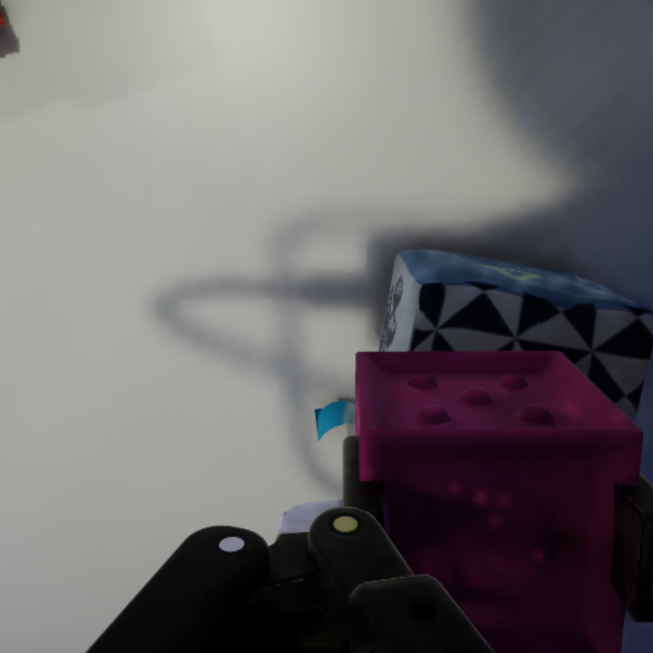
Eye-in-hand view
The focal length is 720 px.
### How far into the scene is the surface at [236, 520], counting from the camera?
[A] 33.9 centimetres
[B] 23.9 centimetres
A

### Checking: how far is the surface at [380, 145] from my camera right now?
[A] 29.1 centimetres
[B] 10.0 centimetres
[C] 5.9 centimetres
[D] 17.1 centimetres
A

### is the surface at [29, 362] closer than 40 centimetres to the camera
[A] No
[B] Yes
B

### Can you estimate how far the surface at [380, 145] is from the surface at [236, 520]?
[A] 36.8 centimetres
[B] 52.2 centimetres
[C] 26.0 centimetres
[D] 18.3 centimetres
D

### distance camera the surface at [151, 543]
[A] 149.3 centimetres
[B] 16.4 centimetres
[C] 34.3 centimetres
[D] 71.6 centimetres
C

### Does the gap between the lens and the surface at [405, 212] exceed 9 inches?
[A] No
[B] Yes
B

